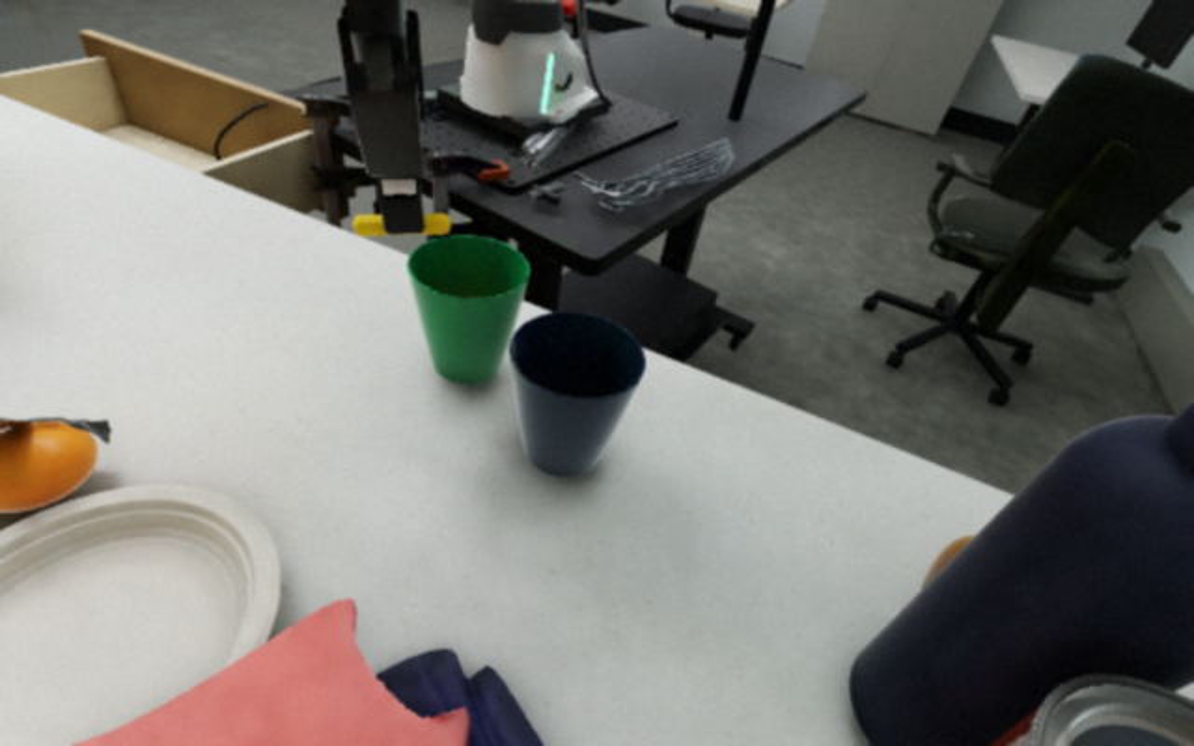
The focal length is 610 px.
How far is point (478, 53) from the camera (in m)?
0.812
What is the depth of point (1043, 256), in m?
1.636
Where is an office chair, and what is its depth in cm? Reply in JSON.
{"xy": [1086, 129], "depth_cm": 142.3}
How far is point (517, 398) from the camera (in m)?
0.352
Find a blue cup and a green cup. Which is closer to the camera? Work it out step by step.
Blue cup: pixel (586, 360), depth ≈ 39.8 cm
Green cup: pixel (489, 278), depth ≈ 44.3 cm
Comparison: 39.8 < 44.3
Closer: blue cup
